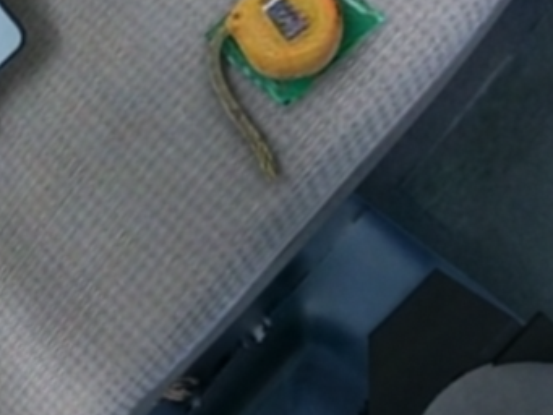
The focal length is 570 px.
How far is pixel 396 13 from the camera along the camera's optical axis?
0.376 m

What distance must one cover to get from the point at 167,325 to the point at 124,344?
0.038 meters

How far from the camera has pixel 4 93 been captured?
1.387 ft

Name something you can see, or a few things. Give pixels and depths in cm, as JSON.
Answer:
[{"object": "orange tape measure", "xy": [292, 28], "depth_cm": 34.5}]

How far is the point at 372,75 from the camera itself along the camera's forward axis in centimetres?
37.8

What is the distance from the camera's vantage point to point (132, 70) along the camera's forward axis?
1.329 feet

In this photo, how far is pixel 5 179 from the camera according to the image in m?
0.420

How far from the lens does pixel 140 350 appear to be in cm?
39.9

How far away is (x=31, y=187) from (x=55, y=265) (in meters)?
0.061

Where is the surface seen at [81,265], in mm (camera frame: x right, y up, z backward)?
(-143, -44, -407)

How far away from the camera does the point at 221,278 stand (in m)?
0.391

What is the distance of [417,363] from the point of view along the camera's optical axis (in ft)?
1.552

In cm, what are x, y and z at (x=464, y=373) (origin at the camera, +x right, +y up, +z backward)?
(12.3, -11.6, -36.5)
